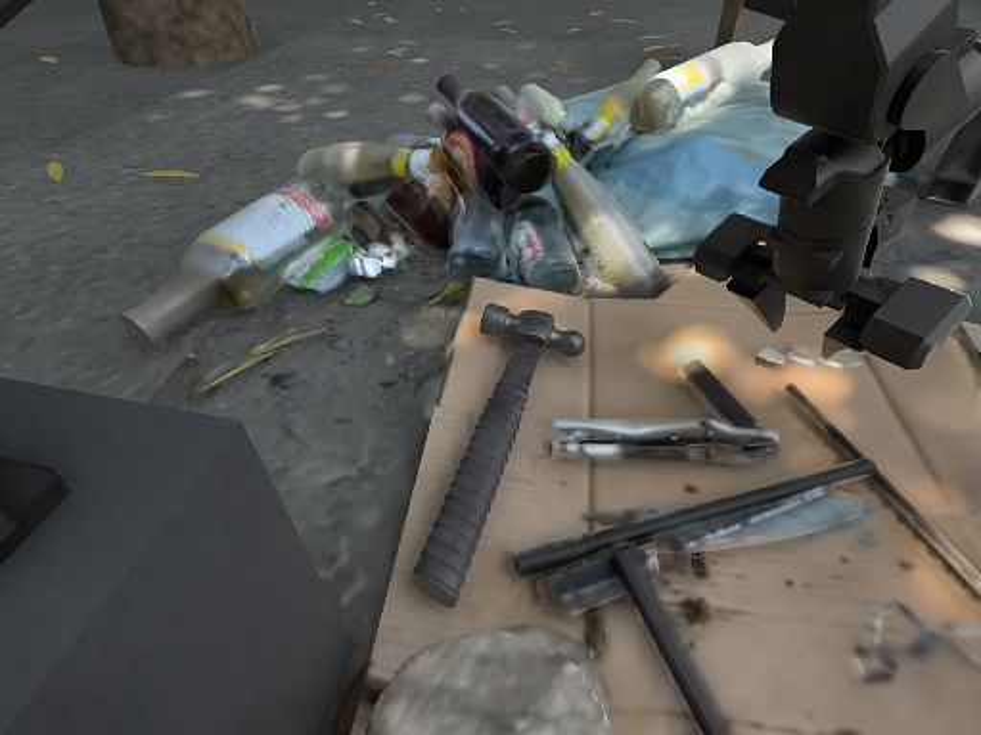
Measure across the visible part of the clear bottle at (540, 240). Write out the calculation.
True span ~ 8.0 cm
Edges: (507, 252), (565, 233)
Span in pixels = sqrt((565 - 507)**2 + (252 - 233)**2) = 61 px
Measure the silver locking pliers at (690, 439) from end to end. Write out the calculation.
True span ~ 19.8 cm
Edges: (550, 434), (779, 443)
Span in pixels = sqrt((779 - 550)**2 + (443 - 434)**2) = 229 px
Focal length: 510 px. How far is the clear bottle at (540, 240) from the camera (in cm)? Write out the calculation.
Depth = focal length * true span / span in pixels = 510 * 8.0 / 61 = 66.9 cm
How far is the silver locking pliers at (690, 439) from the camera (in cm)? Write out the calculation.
Depth = focal length * true span / span in pixels = 510 * 19.8 / 229 = 44.1 cm
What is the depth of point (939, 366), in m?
0.51
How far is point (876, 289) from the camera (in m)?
0.37
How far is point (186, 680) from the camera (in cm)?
18.7
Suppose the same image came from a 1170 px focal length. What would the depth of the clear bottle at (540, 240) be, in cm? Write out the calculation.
Depth = focal length * true span / span in pixels = 1170 * 8.0 / 61 = 153.4 cm
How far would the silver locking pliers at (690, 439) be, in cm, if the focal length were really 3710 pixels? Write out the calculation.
Depth = focal length * true span / span in pixels = 3710 * 19.8 / 229 = 320.8 cm
